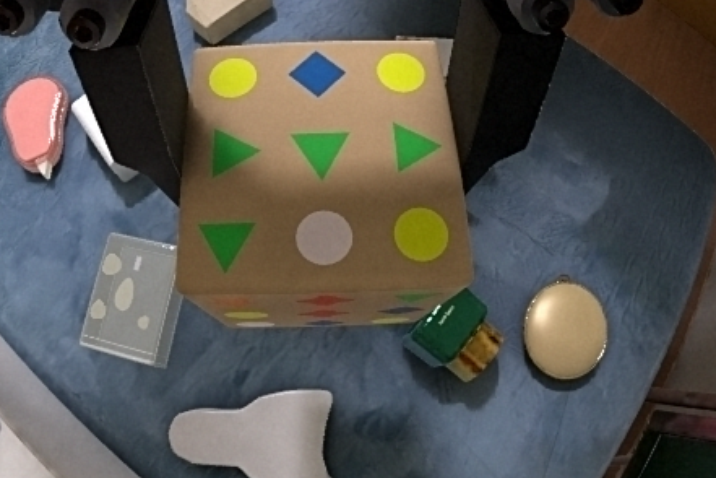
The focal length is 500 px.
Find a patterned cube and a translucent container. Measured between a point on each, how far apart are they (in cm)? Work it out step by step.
Patterned cube: at (366, 194), depth ≈ 9.3 cm
Translucent container: at (122, 298), depth ≈ 25.0 cm
Gap in the image plane ≈ 11.4 cm
Depth gap = 25.0 − 9.3 = 15.7 cm
Total distance = √(gap in the image plane² + depth gap²) = √(11.4² + 15.7²) = 19.4 cm
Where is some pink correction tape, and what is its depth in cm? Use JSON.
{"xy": [30, 143], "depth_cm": 30.3}
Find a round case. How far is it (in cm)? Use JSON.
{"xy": [570, 325], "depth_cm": 24.3}
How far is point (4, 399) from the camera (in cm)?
18.8
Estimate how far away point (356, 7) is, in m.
0.349
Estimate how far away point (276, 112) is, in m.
0.101
